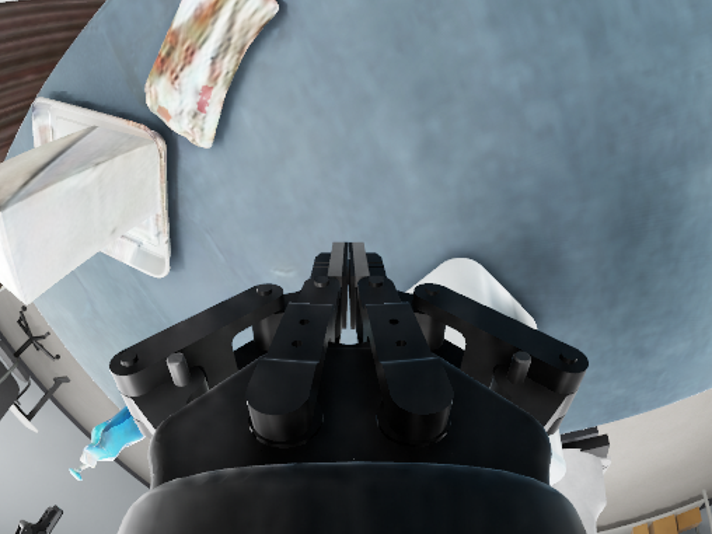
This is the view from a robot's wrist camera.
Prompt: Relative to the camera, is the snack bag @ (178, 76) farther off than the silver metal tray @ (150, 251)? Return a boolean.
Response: false

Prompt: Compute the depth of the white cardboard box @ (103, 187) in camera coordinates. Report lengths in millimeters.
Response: 258 mm

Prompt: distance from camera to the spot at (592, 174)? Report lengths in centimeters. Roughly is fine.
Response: 24 cm

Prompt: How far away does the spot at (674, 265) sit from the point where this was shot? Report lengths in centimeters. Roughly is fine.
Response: 25 cm

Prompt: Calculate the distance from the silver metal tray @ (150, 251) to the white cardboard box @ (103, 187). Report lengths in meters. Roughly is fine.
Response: 0.15 m

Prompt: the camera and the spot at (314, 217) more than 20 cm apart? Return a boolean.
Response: true

